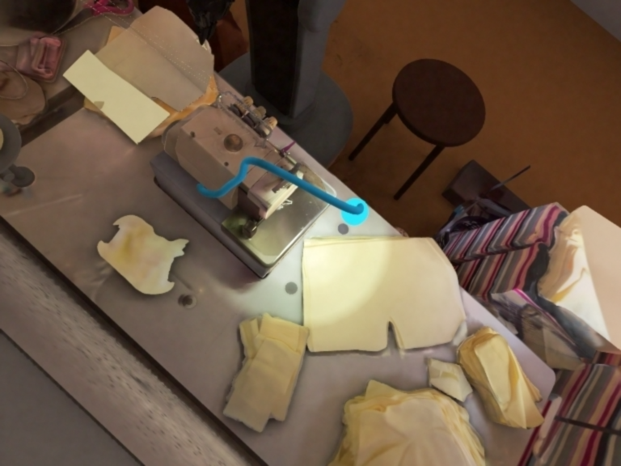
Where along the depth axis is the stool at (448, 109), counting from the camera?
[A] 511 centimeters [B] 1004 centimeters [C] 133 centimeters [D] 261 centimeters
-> C
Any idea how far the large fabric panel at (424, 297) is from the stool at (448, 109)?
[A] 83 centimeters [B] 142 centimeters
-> A
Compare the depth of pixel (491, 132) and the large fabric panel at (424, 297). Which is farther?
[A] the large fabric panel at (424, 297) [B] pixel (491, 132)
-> B
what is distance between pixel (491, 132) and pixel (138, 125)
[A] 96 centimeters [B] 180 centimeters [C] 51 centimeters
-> B
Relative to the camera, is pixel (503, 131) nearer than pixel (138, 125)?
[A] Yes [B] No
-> B
